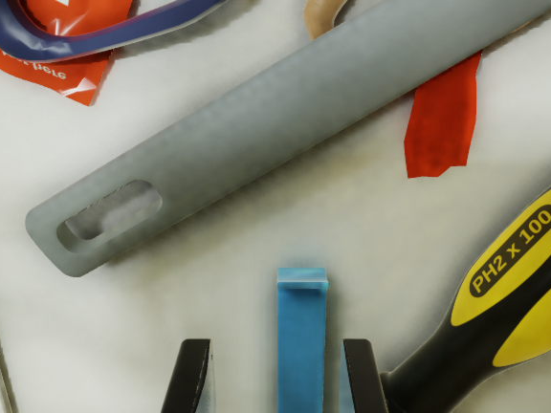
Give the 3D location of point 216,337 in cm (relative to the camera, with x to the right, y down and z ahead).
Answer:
(-1.7, 3.8, 17.9)

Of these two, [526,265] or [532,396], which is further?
[532,396]

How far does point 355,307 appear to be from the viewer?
0.174 meters

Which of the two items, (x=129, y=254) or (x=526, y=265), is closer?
(x=526, y=265)

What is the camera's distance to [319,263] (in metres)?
0.169

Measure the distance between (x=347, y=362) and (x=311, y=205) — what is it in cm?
4.7

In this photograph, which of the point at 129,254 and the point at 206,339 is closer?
the point at 206,339

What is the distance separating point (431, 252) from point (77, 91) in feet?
0.332

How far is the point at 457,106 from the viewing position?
0.482ft

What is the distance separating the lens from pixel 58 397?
0.187 m

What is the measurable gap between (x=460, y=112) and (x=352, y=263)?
0.164 ft

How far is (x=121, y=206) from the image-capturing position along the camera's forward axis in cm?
16.4

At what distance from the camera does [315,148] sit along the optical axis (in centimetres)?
15.8

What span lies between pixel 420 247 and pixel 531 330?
3.6 cm

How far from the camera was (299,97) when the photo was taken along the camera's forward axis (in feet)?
0.447

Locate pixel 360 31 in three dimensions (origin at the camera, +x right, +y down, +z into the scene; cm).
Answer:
(1.8, -3.8, 13.1)

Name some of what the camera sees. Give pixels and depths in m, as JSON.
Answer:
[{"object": "blue handled scissors", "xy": [50, 48], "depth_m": 0.138}, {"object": "yellow black screwdriver", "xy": [531, 316], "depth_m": 0.143}]

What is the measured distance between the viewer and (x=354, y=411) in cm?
11.6
